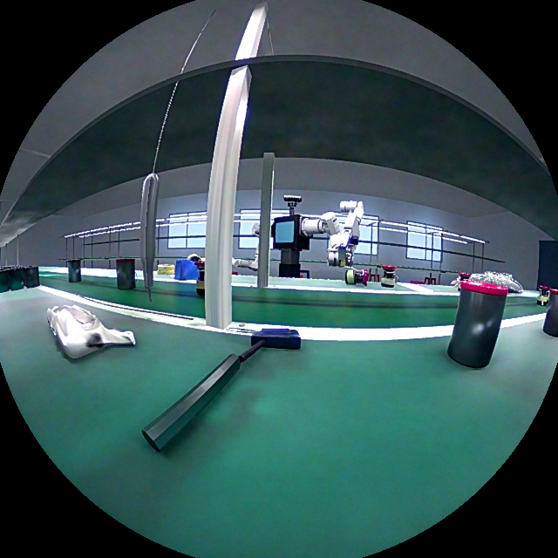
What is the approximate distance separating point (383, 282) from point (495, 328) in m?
0.73

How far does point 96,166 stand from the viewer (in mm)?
528

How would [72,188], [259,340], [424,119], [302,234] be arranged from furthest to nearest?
1. [302,234]
2. [72,188]
3. [424,119]
4. [259,340]

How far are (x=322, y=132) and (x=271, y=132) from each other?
0.16 metres

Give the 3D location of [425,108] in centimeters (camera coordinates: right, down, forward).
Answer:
(36.4, -42.5, 27.2)

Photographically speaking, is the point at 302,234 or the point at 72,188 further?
the point at 302,234

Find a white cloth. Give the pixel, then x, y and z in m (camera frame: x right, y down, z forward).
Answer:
[71,324], at (-0.247, 0.054, 0.141)

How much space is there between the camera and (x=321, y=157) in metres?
0.69

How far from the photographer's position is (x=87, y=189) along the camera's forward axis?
72.7 cm

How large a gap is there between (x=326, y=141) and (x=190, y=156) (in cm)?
53.4

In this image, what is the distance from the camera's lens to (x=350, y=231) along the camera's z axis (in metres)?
0.87

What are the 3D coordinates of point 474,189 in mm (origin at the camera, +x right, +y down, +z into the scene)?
(965, -440, 577)

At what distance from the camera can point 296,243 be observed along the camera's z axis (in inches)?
62.05

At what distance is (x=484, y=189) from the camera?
20.89 inches

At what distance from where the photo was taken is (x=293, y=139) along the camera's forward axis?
0.57 meters

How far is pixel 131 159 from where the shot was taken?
57.5cm

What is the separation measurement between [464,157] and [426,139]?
193 mm

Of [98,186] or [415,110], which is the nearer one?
[415,110]
